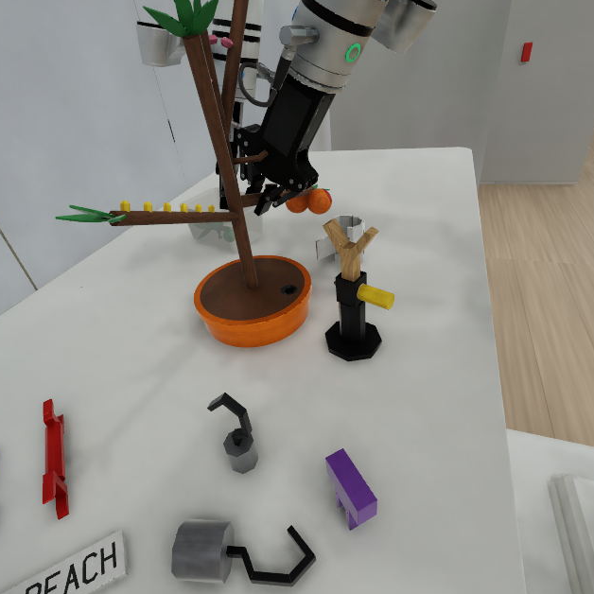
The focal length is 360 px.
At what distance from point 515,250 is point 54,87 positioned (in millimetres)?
1916

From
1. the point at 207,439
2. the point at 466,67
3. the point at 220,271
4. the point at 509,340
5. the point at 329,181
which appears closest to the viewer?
the point at 207,439

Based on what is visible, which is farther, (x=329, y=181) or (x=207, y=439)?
(x=329, y=181)

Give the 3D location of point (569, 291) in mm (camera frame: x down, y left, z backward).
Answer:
(-28, -1086, -1513)

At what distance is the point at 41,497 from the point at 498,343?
4.568 feet

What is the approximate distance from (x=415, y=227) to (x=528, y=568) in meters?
0.520

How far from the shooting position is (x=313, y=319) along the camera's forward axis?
1.310ft

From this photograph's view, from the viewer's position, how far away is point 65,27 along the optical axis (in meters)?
0.486

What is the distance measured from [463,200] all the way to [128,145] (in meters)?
0.599

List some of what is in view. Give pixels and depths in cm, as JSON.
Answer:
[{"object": "tree", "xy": [274, 291], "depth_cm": 38.5}, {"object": "red forked bar", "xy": [52, 472], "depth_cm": 25.7}, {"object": "big weight", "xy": [210, 544], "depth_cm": 21.2}, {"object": "forked branch prop", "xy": [337, 236], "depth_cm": 29.8}, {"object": "name tag", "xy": [106, 552], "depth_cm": 23.2}, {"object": "clip", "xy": [364, 510], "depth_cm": 20.7}]

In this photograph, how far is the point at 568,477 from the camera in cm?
63.2

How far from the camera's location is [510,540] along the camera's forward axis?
22.8 cm

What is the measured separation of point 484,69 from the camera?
1480 mm

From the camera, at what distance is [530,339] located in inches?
52.58

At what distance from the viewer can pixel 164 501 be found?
260 mm

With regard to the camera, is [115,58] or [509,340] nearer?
[115,58]

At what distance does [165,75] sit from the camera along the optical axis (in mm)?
686

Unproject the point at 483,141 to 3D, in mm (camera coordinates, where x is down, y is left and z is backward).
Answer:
(-715, -845, -1644)
